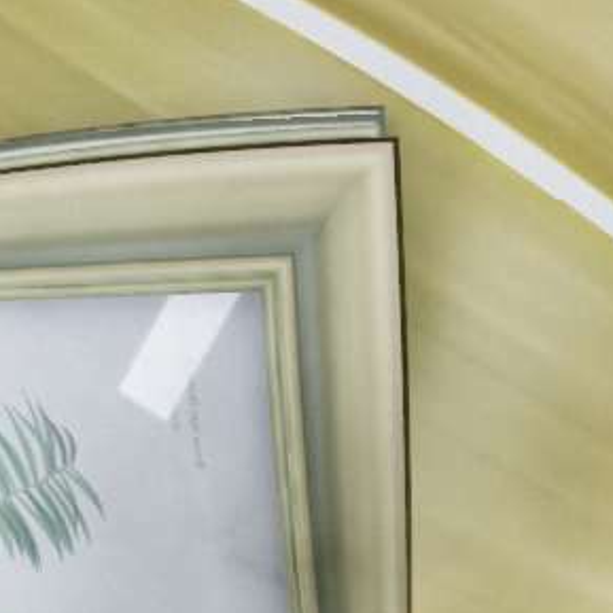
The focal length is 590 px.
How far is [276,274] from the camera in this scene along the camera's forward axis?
105 mm

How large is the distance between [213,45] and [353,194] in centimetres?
10.8

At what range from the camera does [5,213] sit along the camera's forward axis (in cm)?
10.4

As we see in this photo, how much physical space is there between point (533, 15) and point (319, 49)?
72 mm

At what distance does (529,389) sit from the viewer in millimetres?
181

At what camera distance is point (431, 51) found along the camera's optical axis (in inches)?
6.67

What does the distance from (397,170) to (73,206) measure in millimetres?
59

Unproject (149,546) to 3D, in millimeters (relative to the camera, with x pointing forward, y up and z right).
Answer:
(121, -54, -36)

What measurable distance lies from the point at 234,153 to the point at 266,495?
0.223 ft

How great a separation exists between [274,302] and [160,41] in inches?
4.65

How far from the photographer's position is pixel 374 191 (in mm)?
94

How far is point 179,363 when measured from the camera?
0.115 metres

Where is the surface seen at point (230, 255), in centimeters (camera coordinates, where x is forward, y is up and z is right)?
(10.7, 0.9, -1.4)

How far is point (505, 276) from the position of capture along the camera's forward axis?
17.7cm

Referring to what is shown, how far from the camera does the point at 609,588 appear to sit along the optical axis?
0.188m

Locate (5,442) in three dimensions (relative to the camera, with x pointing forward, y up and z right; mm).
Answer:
(121, -32, -70)

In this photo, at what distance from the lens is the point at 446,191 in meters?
0.175
